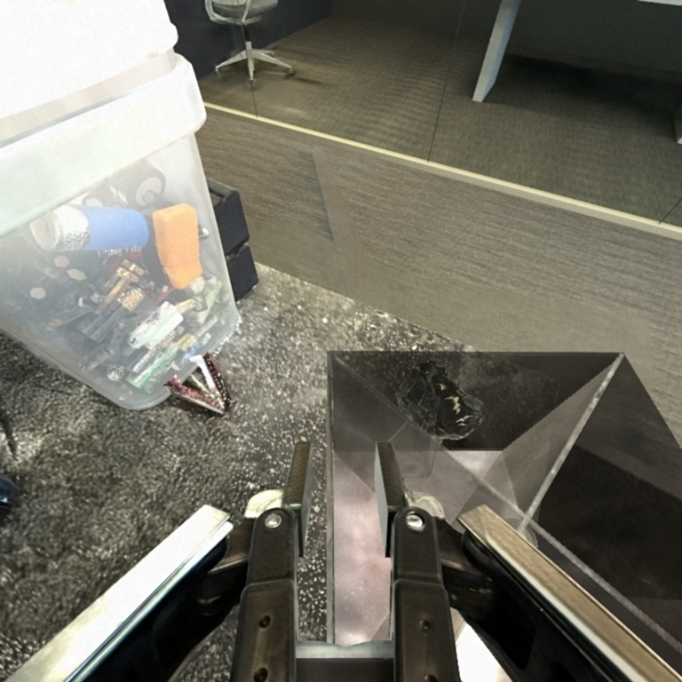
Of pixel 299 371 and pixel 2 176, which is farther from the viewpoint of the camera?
pixel 299 371

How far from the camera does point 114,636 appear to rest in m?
0.069

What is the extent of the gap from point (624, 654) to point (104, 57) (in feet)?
0.875

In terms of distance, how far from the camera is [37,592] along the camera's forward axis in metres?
0.233

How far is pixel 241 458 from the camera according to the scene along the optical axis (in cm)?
28.7

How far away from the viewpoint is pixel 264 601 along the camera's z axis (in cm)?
7.3

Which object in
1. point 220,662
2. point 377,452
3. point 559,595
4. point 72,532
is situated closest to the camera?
point 559,595

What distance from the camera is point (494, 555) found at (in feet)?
0.280

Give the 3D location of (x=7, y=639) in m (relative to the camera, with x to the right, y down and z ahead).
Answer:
(-0.214, 0.192, 0.219)

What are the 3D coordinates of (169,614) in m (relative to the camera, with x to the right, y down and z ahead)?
(-0.045, 0.071, 0.088)

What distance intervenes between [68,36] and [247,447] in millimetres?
268

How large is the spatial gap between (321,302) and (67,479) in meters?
0.278

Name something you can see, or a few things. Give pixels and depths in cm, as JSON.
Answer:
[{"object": "small bag", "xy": [464, 412], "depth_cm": 13.2}, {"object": "clip", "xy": [203, 400], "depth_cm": 29.3}]

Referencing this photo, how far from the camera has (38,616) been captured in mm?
226

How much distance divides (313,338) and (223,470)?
0.151 metres

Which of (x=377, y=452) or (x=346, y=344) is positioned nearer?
(x=377, y=452)

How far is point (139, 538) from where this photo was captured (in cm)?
25.3

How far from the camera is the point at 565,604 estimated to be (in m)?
0.074
